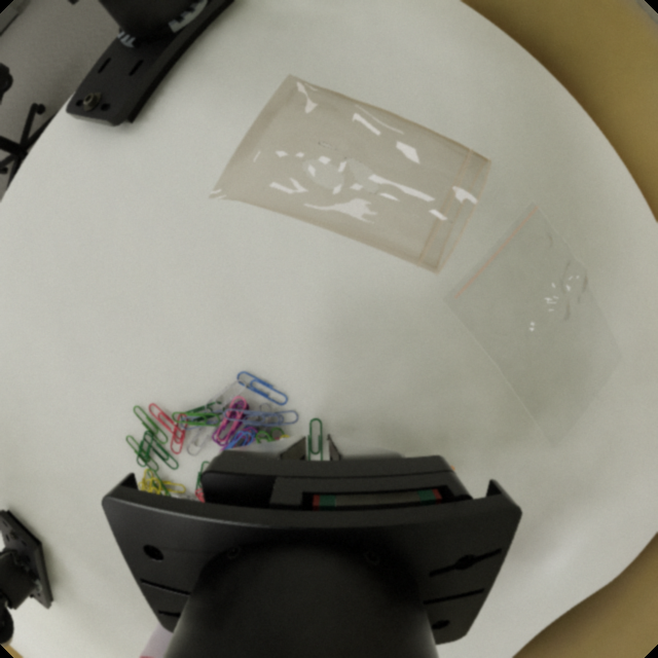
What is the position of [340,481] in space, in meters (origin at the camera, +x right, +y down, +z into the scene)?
(0.003, 0.036, 0.069)

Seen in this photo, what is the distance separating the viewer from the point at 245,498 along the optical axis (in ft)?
0.235

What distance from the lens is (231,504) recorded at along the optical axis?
7.2 centimetres

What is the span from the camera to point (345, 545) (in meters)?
0.054

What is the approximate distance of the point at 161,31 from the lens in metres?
0.122

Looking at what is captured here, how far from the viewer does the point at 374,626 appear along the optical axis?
0.111ft

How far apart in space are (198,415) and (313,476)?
0.386 feet

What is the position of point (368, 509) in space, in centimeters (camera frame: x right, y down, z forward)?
(0.9, 4.0, 6.1)

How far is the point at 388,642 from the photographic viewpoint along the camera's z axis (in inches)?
1.22

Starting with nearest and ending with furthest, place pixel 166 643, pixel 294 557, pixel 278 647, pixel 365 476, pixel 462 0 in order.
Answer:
pixel 278 647
pixel 294 557
pixel 365 476
pixel 166 643
pixel 462 0

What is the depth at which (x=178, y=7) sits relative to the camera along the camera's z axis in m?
0.112

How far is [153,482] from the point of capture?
0.172 meters

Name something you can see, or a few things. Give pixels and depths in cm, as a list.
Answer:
- flat clear plastic bag (570, 333): 16.6 cm

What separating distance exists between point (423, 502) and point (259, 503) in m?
0.041

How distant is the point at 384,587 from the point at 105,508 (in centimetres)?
6.6

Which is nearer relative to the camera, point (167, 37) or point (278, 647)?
point (278, 647)

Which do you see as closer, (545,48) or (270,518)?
(270,518)

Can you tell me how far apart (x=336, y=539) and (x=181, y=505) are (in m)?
0.034
